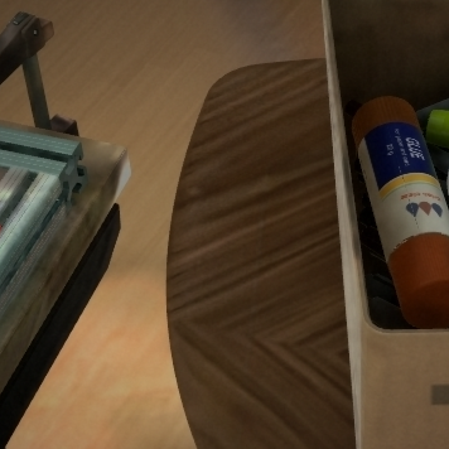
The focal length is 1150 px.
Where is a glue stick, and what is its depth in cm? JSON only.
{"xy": [402, 223], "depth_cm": 40.7}
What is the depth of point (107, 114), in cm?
212.2
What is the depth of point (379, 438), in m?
0.344
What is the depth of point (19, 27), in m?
0.837
